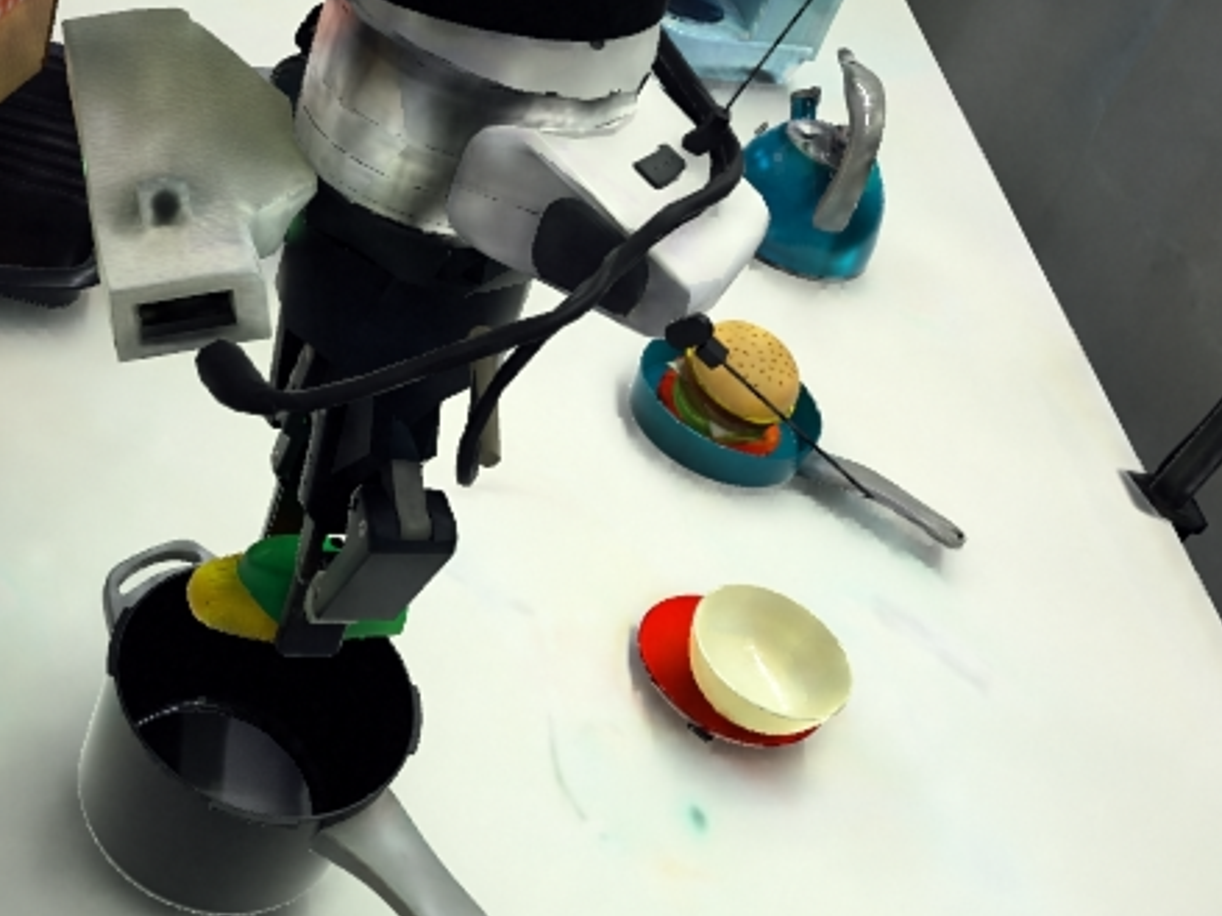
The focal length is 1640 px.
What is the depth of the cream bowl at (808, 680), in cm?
76.8
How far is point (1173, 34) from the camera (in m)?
1.86
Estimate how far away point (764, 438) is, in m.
0.95
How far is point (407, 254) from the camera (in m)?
0.43
